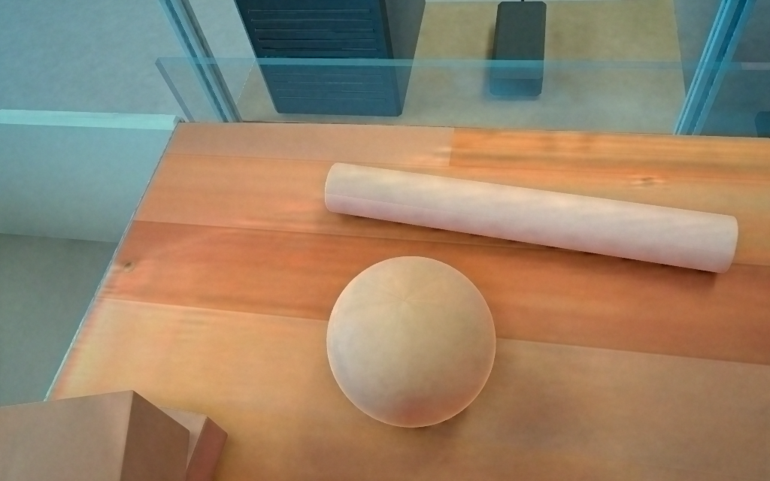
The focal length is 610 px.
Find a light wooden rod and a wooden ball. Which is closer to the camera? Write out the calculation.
Light wooden rod: pixel (508, 215), depth ~ 17.5 cm
Wooden ball: pixel (411, 322), depth ~ 13.1 cm
Comparison: 13.1 < 17.5
Closer: wooden ball
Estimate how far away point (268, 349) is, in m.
0.177
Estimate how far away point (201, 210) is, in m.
0.210
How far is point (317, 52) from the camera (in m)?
0.665
